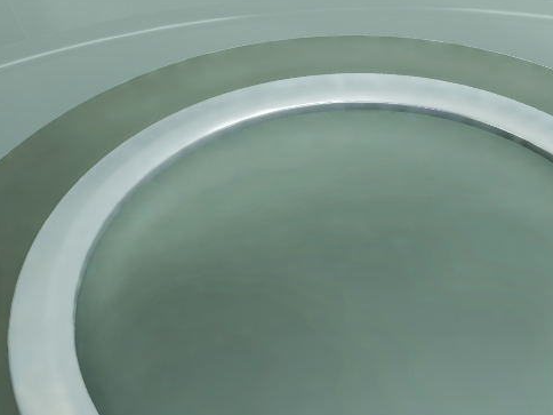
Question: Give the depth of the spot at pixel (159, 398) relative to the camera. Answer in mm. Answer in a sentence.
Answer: The picture puts the spot at pixel (159, 398) at a depth of 62 mm.

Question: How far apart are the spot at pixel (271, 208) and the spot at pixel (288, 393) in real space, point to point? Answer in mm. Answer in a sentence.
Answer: The spot at pixel (271, 208) and the spot at pixel (288, 393) are 11 mm apart.

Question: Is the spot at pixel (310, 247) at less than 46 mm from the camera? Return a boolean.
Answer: false

